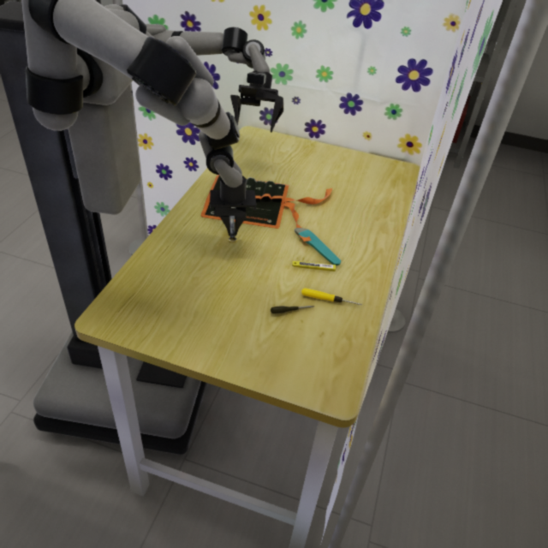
How far would I have to move to get from pixel (528, 239) to the yellow screwdriver at (325, 296) in a straight line (cm)? Leave out the unit.
190

Which sits closer to the camera, pixel (502, 441) or the yellow screwdriver at (325, 296), in this frame?
yellow screwdriver at (325, 296)

what depth is pixel (276, 368) at
I need it in cm. Leave out the unit.
104

Is pixel (528, 239) more than 400 cm from where the picture was taken? Return a boolean.
false

Distance from pixel (174, 106) to pixel (169, 268) (cm)? Leave out the unit.
47

Check whether the distance from the camera to pixel (38, 178) exceeds 300 cm. Return a boolean.
false

Please report the distance between the lens and pixel (217, 262). I need it in cm. Leave out the unit.
126

Checking: how far is pixel (169, 268) from my camera right now (cm)? Leave out the unit.
123

